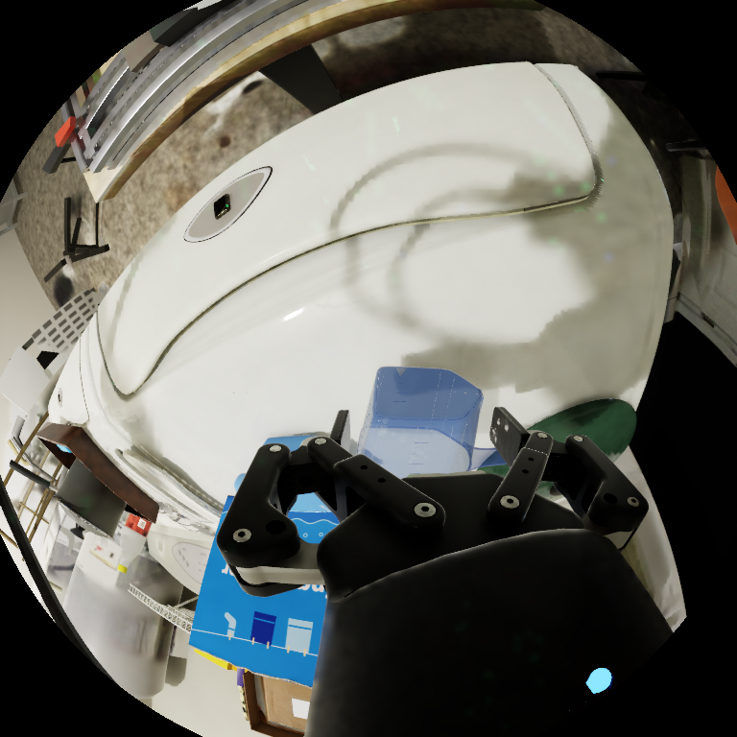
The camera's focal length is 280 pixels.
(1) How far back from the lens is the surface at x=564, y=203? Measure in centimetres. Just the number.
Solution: 12.1
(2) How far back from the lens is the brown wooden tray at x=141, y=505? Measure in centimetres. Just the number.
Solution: 43.5
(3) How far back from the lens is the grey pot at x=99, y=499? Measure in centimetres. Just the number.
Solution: 36.4
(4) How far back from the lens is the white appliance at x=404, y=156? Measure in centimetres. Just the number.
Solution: 13.4
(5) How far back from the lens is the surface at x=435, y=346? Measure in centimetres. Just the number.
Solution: 17.8
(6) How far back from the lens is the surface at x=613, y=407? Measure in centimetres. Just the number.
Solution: 19.9
